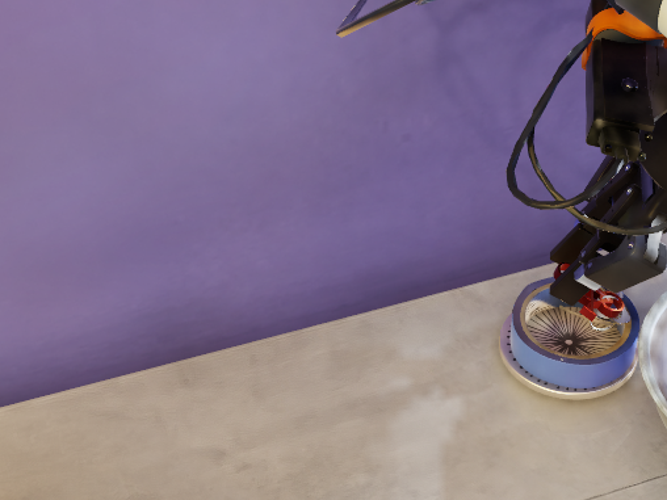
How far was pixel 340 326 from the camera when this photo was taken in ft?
3.325

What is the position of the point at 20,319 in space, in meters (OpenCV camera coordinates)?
(-0.220, 0.049, 0.940)

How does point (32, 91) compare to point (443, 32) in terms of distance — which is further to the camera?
point (443, 32)

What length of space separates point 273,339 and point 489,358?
0.163m

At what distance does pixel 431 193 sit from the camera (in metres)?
1.007

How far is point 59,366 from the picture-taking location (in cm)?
98.2

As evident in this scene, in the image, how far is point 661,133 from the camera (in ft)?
2.739

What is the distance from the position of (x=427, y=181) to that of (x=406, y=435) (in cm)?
19.5

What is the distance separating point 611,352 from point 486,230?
0.541ft

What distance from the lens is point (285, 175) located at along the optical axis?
944mm

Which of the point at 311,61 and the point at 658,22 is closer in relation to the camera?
the point at 658,22

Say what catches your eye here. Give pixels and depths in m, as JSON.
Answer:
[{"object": "blue masking tape", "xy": [605, 369], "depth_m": 0.938}]

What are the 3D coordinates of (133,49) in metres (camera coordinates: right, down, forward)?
(-0.126, -0.126, 0.834)

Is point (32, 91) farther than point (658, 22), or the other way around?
point (32, 91)

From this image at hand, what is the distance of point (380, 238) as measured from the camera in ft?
3.339

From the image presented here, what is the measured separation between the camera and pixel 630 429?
92.7cm

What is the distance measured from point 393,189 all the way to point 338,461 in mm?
210

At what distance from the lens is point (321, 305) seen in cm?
104.1
